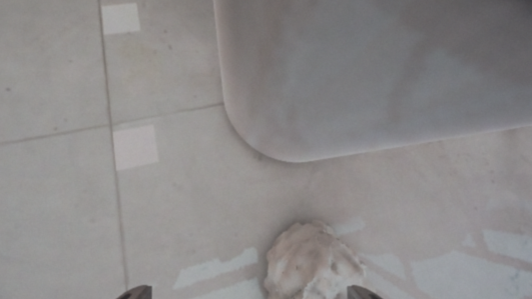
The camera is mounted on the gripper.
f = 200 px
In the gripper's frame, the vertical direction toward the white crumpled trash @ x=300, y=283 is down.
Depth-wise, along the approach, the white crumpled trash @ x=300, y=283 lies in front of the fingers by 2.3 inches.
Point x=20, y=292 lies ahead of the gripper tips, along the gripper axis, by 4.1 inches.
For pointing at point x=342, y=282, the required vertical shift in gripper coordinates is down.
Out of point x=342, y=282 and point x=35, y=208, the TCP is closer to point x=342, y=282.
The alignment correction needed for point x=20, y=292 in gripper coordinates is 8.6 inches left and 2.5 inches down.
